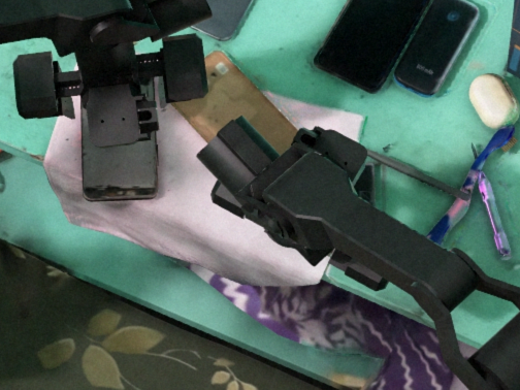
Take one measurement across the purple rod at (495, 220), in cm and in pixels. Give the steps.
Physical size ≈ 9.7 cm
Endpoints: (480, 171), (507, 259)
Size in pixels = √((507 - 480)² + (259 - 171)²) = 92 px
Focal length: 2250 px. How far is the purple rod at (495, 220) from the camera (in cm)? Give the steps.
Distance from the camera = focal length × physical size / size in pixels = 2250 × 9.7 / 92 = 237.2 cm
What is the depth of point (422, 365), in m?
2.512
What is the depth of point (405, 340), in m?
2.521
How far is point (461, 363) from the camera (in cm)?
180.2
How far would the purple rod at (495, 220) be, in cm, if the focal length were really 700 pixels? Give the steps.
Distance from the camera = focal length × physical size / size in pixels = 700 × 9.7 / 92 = 73.8 cm
